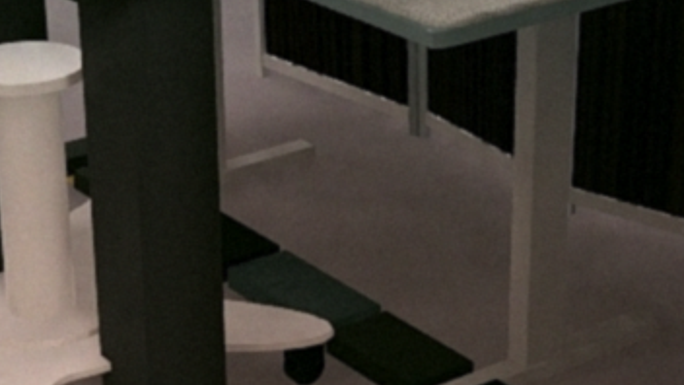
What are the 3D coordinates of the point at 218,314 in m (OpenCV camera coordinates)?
(-0.187, 0.184, 2.775)

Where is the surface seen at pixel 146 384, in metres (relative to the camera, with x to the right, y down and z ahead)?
(-0.292, 0.286, 2.737)

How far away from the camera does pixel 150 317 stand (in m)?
2.69

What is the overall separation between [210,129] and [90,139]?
18.3cm

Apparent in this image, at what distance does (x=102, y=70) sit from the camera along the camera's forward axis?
2.60 meters

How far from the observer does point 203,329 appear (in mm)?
2766

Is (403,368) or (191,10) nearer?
(191,10)

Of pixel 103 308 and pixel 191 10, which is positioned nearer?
pixel 191 10

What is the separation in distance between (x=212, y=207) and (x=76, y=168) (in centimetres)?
110.5

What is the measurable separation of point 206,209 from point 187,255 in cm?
7.5

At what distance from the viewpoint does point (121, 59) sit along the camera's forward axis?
2.55 meters

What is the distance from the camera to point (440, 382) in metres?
2.91

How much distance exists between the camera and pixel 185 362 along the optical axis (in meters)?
2.77

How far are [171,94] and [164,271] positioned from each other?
272mm

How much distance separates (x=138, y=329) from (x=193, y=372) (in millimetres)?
123

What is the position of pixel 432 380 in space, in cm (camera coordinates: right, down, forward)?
(14.2, 29.4, 289.4)

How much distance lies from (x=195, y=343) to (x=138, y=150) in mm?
344

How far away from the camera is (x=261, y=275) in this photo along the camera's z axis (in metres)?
3.23

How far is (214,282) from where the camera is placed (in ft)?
9.03

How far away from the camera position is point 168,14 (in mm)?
2543
